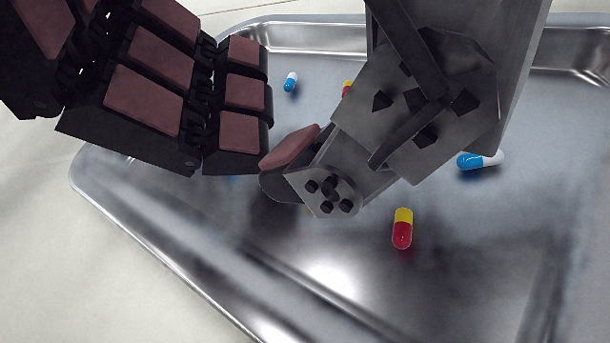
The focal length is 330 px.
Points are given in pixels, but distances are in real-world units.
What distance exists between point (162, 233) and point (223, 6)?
371 millimetres

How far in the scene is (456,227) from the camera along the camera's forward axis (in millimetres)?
135

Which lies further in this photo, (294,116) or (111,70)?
(294,116)

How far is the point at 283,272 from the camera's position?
144mm

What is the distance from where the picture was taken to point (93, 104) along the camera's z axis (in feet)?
0.389

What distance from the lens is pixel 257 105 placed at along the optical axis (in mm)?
174

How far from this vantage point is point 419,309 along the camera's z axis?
0.118 meters

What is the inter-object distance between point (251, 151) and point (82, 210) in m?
0.149

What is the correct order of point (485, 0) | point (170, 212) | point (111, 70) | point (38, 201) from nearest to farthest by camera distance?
1. point (485, 0)
2. point (111, 70)
3. point (170, 212)
4. point (38, 201)

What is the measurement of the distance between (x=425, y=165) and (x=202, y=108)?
0.444ft

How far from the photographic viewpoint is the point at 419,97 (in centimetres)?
5.7

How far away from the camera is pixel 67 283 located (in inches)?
7.13

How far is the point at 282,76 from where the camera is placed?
0.258 metres

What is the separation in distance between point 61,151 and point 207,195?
18.8 cm

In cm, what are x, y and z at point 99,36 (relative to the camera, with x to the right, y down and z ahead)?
(-9.2, -6.1, 14.6)

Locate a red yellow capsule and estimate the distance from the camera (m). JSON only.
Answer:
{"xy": [402, 220], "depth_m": 0.134}

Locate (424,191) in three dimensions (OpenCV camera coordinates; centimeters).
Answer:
(5.5, 0.9, 15.0)
